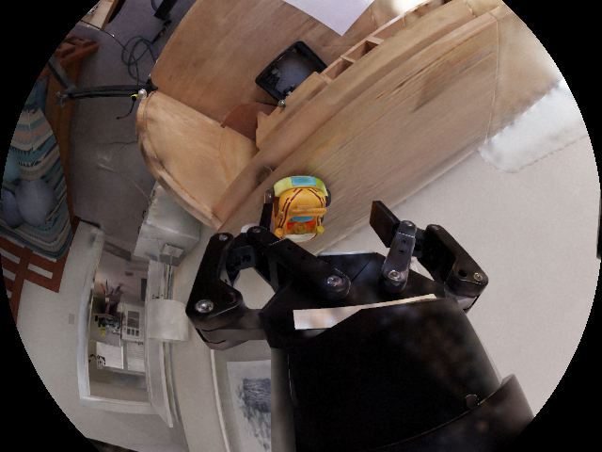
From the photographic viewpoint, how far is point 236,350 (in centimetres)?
65.9

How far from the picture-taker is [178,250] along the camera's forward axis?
1.266m

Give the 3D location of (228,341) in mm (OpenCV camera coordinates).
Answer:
(-31, 48, 74)

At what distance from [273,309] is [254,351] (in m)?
0.662

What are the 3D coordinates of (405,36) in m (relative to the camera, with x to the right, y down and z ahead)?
(0.141, -0.255, 0.171)

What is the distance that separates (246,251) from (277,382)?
0.075 metres

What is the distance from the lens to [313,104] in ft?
0.843

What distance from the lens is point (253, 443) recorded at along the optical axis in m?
0.445

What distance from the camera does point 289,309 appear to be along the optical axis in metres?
0.072

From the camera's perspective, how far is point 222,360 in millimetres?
710

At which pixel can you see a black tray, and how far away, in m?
[298, 72], 0.494 m

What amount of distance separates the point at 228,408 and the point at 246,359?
1.049 feet

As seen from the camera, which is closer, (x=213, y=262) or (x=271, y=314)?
(x=271, y=314)

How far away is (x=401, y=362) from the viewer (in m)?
0.030

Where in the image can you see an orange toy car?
[301,218]

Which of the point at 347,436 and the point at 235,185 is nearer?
the point at 347,436

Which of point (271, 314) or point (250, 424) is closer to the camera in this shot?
point (271, 314)

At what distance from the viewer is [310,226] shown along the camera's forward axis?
0.315 meters
